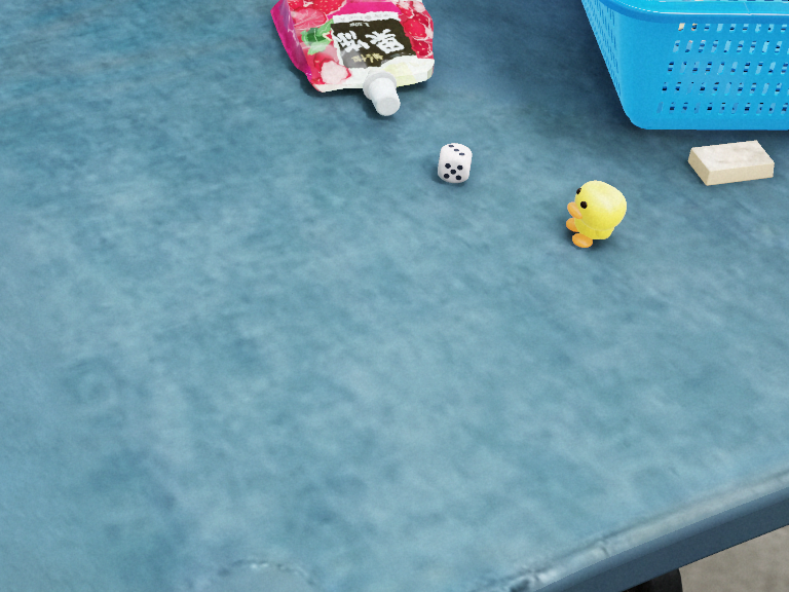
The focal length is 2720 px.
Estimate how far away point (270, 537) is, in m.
1.300
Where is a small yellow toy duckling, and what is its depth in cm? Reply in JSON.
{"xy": [592, 198], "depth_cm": 150.5}
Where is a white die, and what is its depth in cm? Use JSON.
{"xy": [457, 164], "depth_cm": 155.1}
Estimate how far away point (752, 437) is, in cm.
138.9
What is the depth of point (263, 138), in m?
1.586
